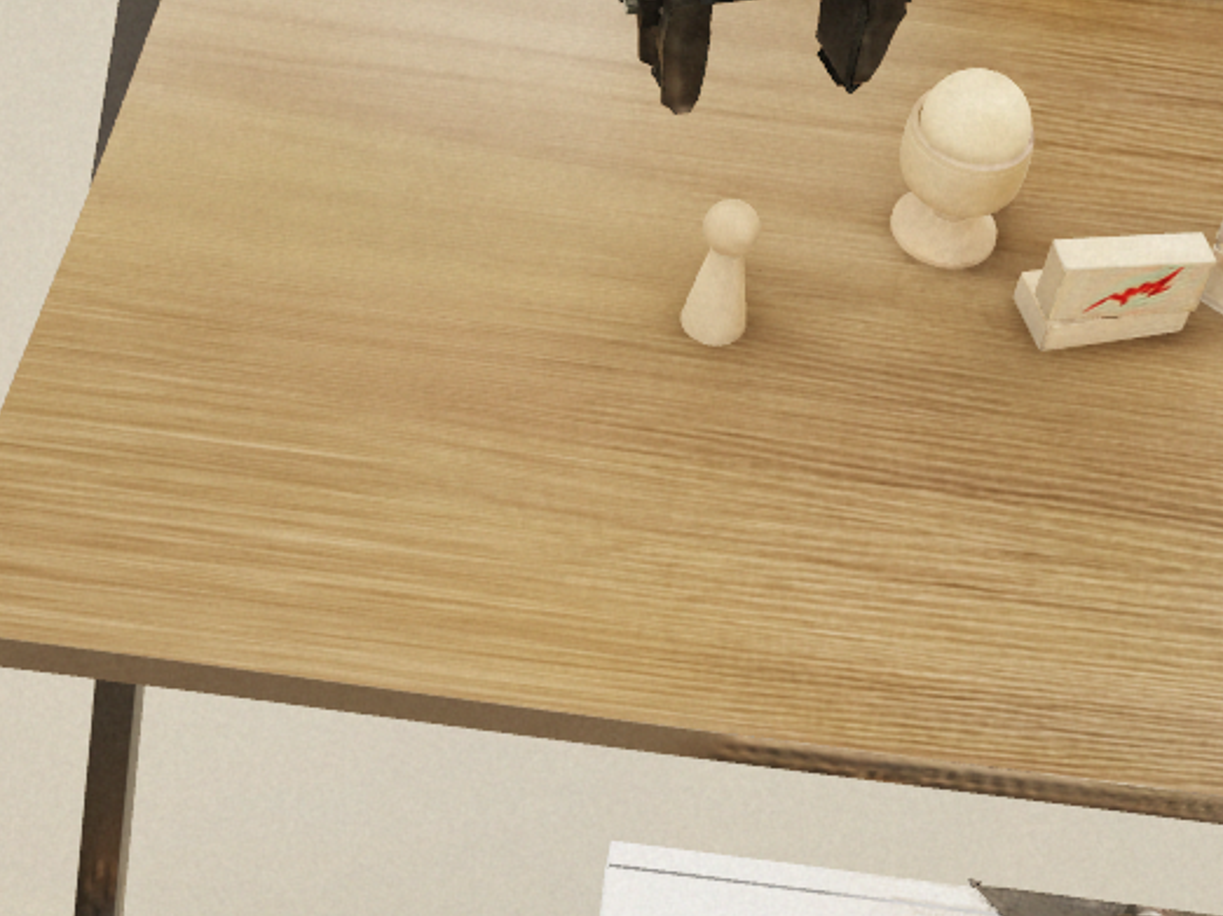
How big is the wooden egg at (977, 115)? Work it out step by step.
Physical size ≈ 4.0 cm
Edge pixels: (921, 115), (1030, 115)
Size in pixels = 1030 - 921 = 109 px
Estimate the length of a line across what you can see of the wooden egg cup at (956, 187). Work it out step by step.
Physical size ≈ 4.3 cm
Edge pixels: (899, 166), (1007, 206)
Size in pixels = √((1007 - 899)² + (206 - 166)²) = 115 px
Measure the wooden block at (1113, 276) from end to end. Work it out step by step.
Physical size ≈ 6.5 cm
Edge pixels: (1038, 281), (1213, 270)
Size in pixels = √((1213 - 1038)² + (281 - 270)²) = 175 px
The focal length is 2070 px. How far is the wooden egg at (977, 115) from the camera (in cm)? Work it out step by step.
Distance from the camera = focal length × physical size / size in pixels = 2070 × 4.0 / 109 = 76.0 cm
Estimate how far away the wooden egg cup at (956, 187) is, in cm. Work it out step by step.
Distance from the camera = focal length × physical size / size in pixels = 2070 × 4.3 / 115 = 77.4 cm
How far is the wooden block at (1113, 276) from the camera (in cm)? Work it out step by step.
Distance from the camera = focal length × physical size / size in pixels = 2070 × 6.5 / 175 = 76.9 cm
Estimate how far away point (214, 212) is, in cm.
77.4
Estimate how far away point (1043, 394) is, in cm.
77.0
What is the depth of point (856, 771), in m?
0.666
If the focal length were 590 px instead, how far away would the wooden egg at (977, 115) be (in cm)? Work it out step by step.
Distance from the camera = focal length × physical size / size in pixels = 590 × 4.0 / 109 = 21.7 cm
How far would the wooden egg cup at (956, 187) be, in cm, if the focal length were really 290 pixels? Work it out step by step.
Distance from the camera = focal length × physical size / size in pixels = 290 × 4.3 / 115 = 10.8 cm
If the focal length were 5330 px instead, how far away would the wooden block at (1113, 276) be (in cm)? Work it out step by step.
Distance from the camera = focal length × physical size / size in pixels = 5330 × 6.5 / 175 = 198.0 cm
